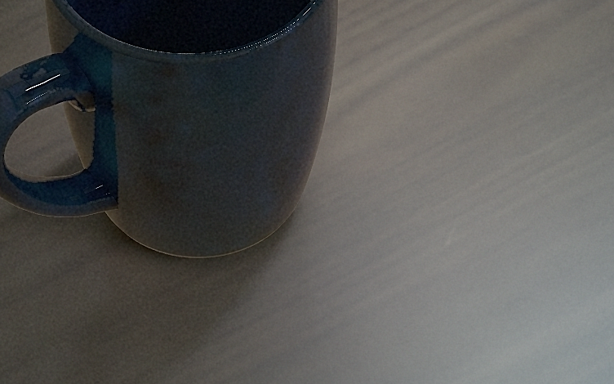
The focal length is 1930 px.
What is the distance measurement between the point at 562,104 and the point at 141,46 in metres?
0.144

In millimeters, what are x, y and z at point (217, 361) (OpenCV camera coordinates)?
(-27, 52, 590)

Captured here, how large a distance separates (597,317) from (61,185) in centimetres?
17.1

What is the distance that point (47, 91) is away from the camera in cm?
53.6

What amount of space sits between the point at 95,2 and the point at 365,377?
0.466ft

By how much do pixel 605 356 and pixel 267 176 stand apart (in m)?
0.118

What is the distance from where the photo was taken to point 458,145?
64.4cm

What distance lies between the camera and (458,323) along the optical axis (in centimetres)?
60.0

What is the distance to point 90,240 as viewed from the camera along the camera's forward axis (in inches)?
24.31

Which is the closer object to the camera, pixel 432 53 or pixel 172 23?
pixel 172 23

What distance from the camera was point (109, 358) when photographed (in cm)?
59.0

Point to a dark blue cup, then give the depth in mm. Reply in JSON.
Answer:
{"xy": [197, 93], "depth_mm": 535}

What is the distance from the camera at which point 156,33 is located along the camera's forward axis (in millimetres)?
626

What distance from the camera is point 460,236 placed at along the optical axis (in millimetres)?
621

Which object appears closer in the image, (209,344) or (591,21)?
(209,344)

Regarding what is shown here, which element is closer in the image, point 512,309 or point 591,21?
point 512,309

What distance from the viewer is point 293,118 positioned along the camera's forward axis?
56.2cm

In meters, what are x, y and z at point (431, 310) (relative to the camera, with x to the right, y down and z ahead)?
(0.039, 0.037, 0.603)
